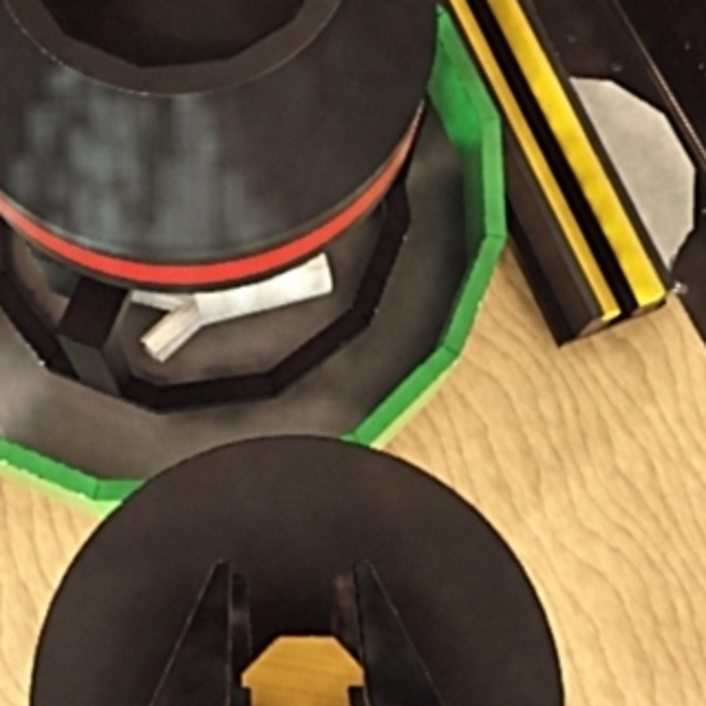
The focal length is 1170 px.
Question: Assess if the kettle at pixel <268, 60> is at a larger distance from the camera than pixel <662, 519>. True or false?
Answer: False

Question: Which has the larger depth value, pixel <261, 23> or pixel <345, 259>? Answer in a sentence.
Answer: Pixel <345, 259>, it's more distant.

Question: Please identify which of pixel <704, 360> and pixel <113, 151> is nearest the camera. Tell me briefly.
Answer: Closer: pixel <113, 151>

Question: Estimate how far the kettle at pixel <268, 60> lies from pixel <484, 351> in the physical scene. I need it in inches. A rough figure will do. Tell me briefly.
Answer: 7 inches

Question: Tell me how far it is between pixel <662, 519> and pixel <636, 184>. I need it in inches. A rough figure will do. Tell me briefly.
Answer: Close to 9 inches.

Question: How far off is pixel <636, 184> from whoever took this picture, in inches? A rough figure will do. Tell me briefly.
Answer: Estimated at 21 inches.

